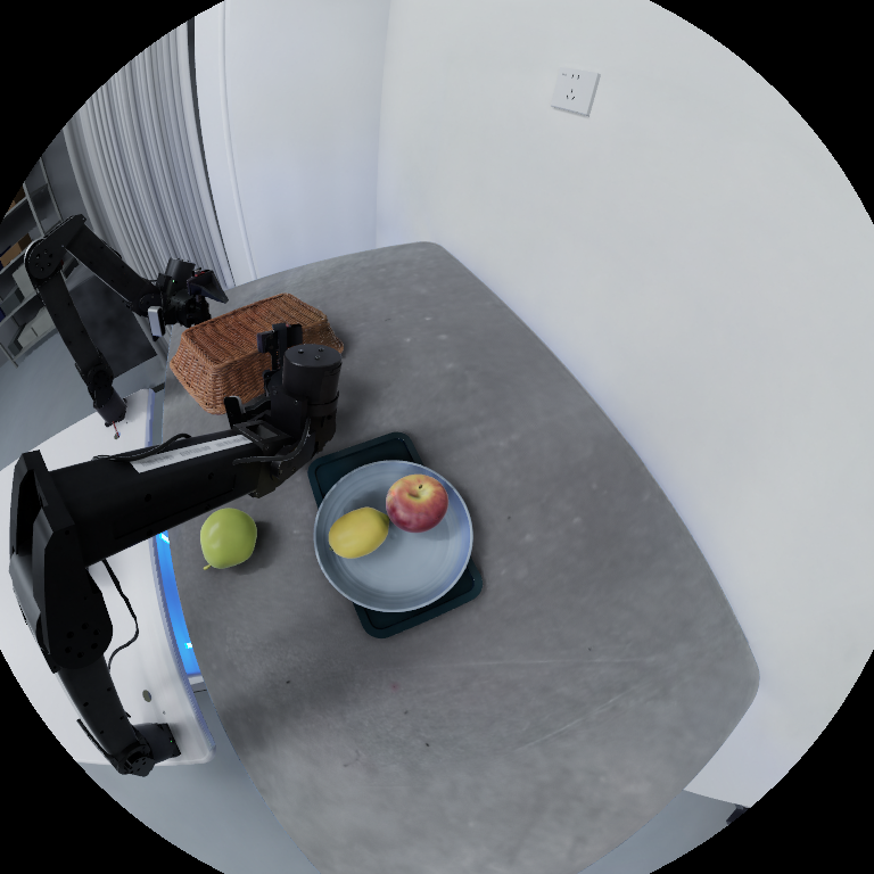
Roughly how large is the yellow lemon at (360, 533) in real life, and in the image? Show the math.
Actual size ≈ 7.0 cm
Edge pixels: (329, 533), (388, 533)
Size in the image = 388 - 329 = 59 px
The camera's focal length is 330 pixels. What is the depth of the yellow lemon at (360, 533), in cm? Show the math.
Depth = focal length * actual size / size in the image = 330 * 7.0 / 59 = 39.2 cm
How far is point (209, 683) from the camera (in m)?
0.28
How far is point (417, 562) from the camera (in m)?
0.40
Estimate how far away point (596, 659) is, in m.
0.35
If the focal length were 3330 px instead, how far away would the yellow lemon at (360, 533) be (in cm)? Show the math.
Depth = focal length * actual size / size in the image = 3330 * 7.0 / 59 = 395.1 cm
